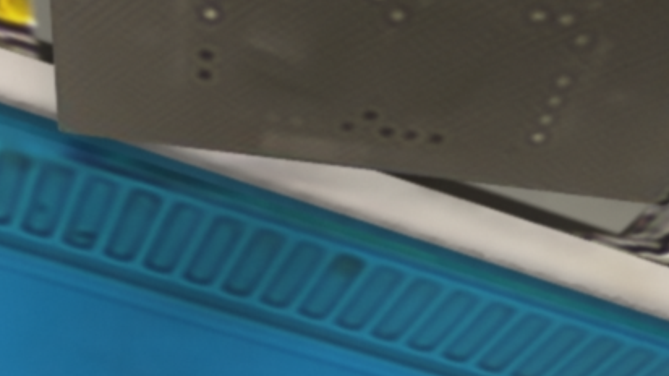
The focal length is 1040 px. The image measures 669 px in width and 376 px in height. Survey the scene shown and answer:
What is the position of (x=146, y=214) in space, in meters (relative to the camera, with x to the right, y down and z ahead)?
(-0.027, 0.004, 0.146)

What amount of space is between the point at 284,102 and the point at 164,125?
1.6 cm

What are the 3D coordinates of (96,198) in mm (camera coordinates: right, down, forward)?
(-33, 1, 144)

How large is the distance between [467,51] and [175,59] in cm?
3.3

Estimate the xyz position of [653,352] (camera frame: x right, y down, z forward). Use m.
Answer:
(0.049, 0.026, 0.166)

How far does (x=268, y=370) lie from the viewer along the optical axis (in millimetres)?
173

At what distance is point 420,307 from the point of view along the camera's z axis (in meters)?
0.160

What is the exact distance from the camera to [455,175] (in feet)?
0.434

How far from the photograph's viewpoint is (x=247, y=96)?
123mm

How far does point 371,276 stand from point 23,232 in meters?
0.052

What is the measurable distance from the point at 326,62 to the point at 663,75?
37 millimetres

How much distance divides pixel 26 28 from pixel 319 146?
0.038 meters

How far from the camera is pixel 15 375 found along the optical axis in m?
0.176

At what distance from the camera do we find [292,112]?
0.411 feet

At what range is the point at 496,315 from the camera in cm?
16.1

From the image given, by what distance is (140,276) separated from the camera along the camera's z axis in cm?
15.6

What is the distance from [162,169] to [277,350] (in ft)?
0.141

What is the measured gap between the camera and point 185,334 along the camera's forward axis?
0.546 feet
